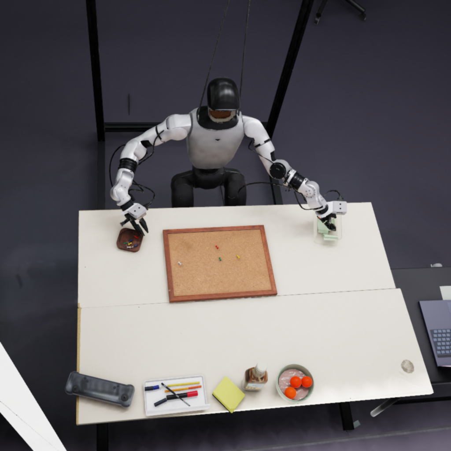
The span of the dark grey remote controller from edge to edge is 7 cm.
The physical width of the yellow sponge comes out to 9 cm.
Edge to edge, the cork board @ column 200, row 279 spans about 40 cm.
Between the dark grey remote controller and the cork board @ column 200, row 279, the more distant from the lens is the cork board.
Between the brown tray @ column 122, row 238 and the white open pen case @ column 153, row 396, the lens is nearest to the white open pen case.
